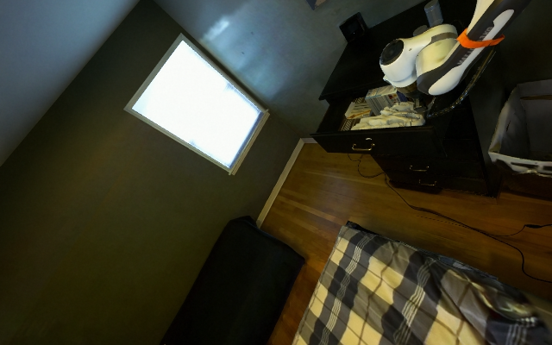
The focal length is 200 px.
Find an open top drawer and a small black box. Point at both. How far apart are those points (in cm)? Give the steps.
Open top drawer: at (418, 144), depth: about 76.8 cm
Small black box: at (352, 30), depth: about 120.2 cm
Offset across the image: about 74.9 cm
Depth offset = 120.2 - 76.8 = 43.4 cm
Straight-line distance = sqrt(offset across the image^2 + depth offset^2) = sqrt(74.9^2 + 43.4^2) = 86.6 cm
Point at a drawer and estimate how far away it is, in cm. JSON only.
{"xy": [480, 186], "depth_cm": 122.2}
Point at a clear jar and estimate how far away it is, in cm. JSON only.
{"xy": [431, 17], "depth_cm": 80.1}
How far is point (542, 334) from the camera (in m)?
0.636
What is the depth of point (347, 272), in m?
1.149
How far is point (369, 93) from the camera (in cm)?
99.9
